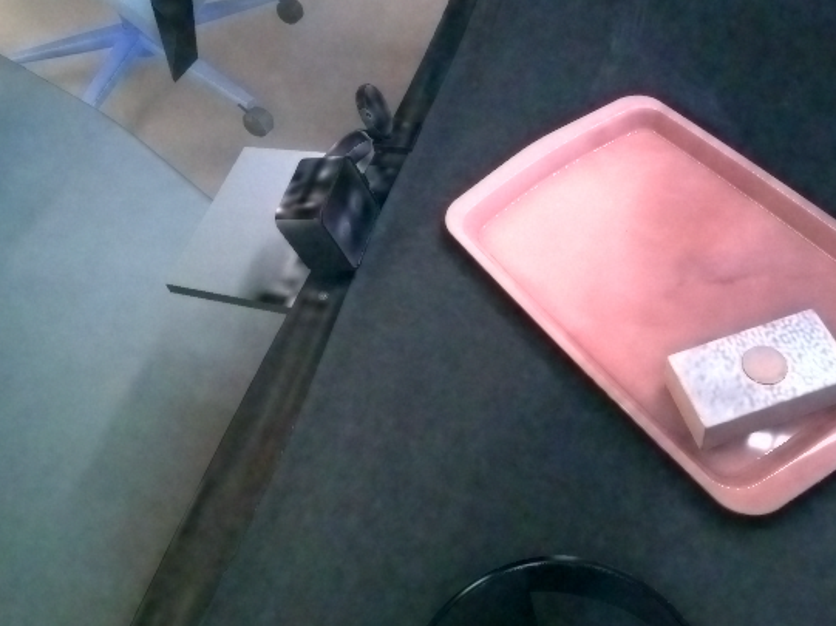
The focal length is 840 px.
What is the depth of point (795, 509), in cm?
34.0
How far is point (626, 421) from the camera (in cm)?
37.1
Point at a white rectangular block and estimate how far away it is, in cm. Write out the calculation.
Position in the image: (700, 382)
Edges: (745, 330), (777, 423)
Apparent size = √((777 − 745)² + (423 − 330)²) = 98 px
Real size ≈ 4.1 cm
Distance = focal length × real size / apparent size = 840 × 4.1 / 98 = 35.1 cm
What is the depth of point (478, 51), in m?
0.550
